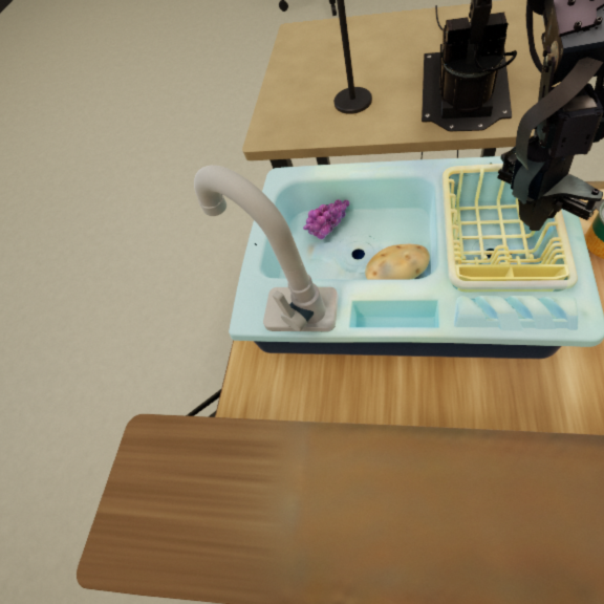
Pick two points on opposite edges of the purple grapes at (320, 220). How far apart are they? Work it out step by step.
True size ≈ 6.3 cm
Endpoints: (309, 233), (339, 200)
Size in the image = sqrt((339 - 309)^2 + (233 - 200)^2) = 45 px
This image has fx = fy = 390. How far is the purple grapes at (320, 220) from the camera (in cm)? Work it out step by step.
Distance from the camera = focal length * true size / size in the image = 390 * 6.3 / 45 = 54.6 cm
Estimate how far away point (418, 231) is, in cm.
53.8
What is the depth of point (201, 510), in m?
0.331
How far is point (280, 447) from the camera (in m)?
0.349
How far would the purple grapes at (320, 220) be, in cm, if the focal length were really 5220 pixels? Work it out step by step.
Distance from the camera = focal length * true size / size in the image = 5220 * 6.3 / 45 = 730.8 cm
